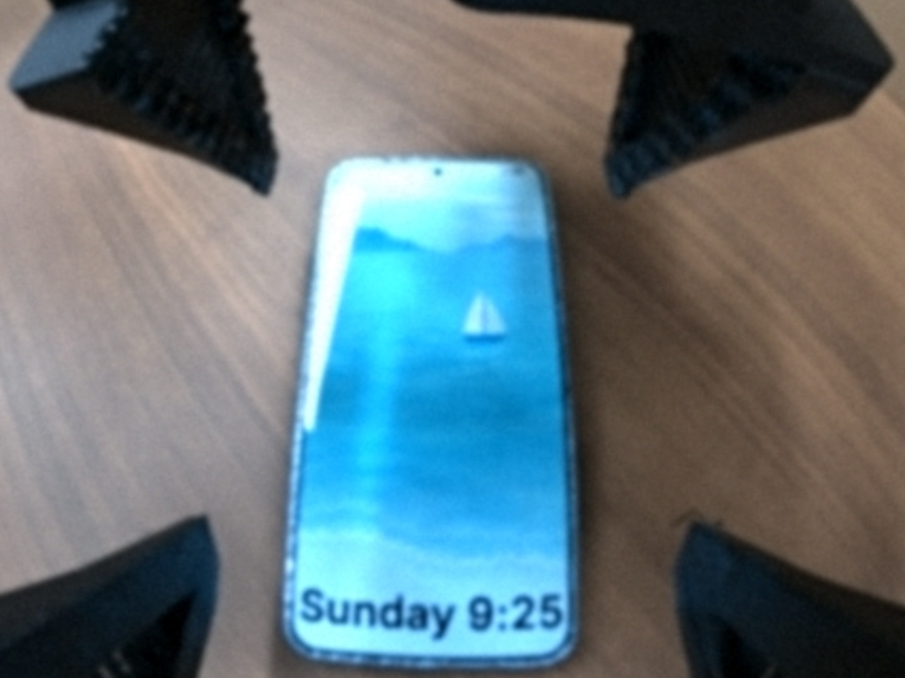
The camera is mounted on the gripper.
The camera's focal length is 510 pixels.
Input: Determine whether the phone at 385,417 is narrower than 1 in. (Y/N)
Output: N.
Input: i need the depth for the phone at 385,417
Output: 12.7 cm.
